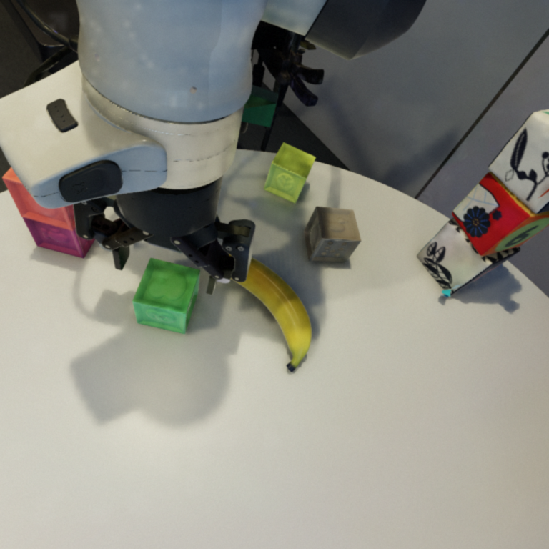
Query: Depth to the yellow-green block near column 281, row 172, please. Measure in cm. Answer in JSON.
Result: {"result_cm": 52.2}
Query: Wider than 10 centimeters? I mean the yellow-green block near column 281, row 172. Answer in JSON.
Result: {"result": false}
